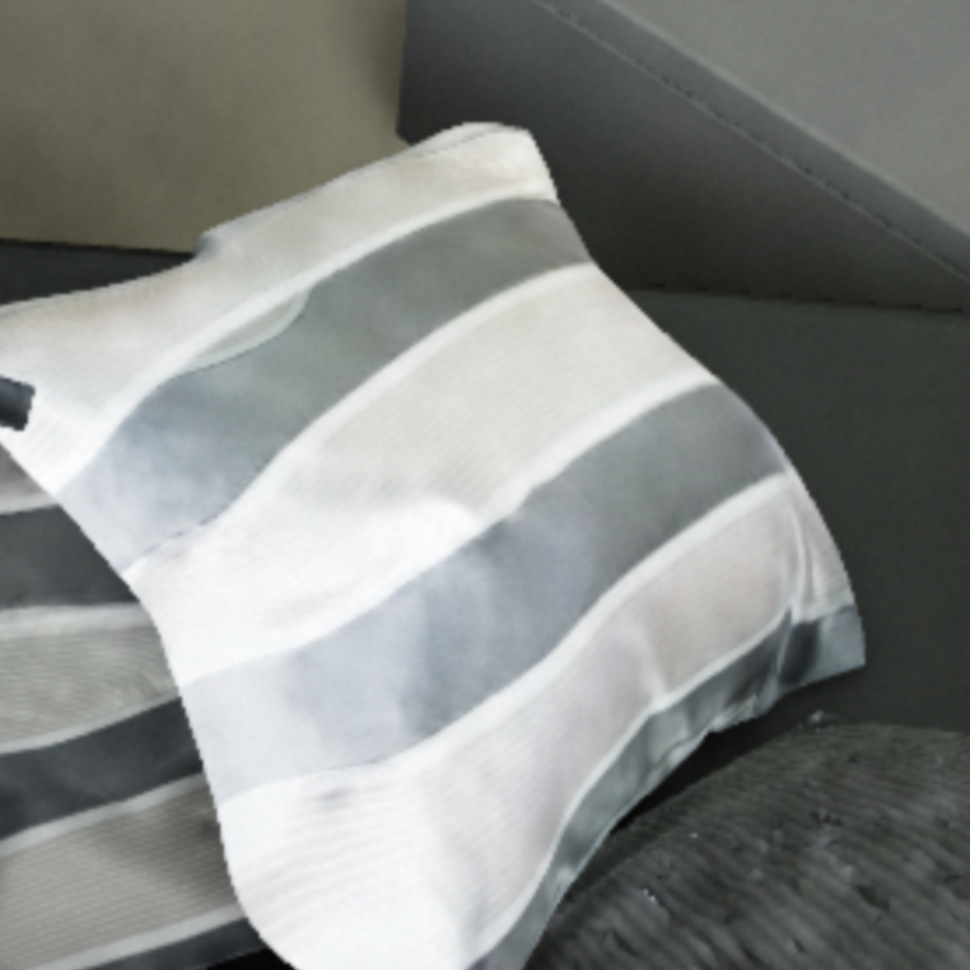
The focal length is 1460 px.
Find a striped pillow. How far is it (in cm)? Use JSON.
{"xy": [407, 684], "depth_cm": 67.8}
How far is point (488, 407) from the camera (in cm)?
72.5
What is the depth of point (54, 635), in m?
0.778
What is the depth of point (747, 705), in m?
0.889
